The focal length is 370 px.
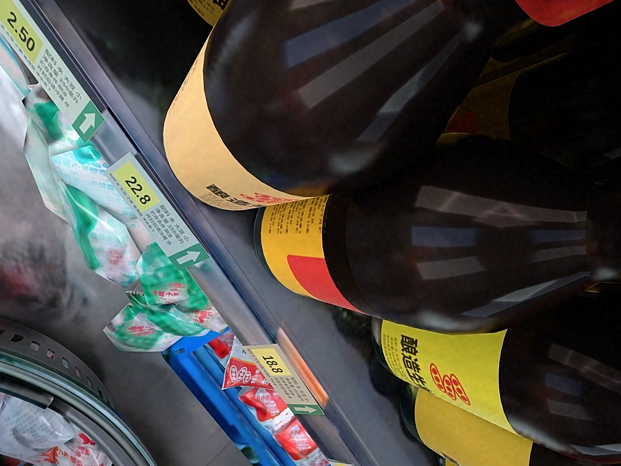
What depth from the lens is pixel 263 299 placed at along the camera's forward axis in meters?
0.351

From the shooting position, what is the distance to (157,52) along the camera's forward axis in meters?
0.305

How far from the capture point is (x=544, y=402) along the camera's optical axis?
24.7 centimetres

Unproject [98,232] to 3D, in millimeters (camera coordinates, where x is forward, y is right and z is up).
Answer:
(425, -243, 0)

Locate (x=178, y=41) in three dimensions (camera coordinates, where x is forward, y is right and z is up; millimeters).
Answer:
(313, -112, 161)

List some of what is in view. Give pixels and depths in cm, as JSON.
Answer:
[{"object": "green white pouch", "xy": [113, 247], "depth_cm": 43.5}, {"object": "black plastic basket", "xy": [87, 403], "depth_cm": 32.0}]

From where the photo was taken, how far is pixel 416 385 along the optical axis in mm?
376

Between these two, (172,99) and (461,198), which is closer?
(461,198)

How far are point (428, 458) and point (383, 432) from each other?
89 mm

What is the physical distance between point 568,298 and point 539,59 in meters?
0.310

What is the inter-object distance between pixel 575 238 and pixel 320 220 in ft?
0.430

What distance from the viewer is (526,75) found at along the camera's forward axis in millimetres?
295

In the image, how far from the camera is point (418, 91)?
4.84 inches

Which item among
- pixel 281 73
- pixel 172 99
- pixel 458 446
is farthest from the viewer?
pixel 458 446

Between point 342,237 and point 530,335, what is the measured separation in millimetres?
164

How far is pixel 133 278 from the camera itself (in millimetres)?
466

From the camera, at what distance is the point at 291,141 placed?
145 mm

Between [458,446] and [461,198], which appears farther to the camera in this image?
[458,446]
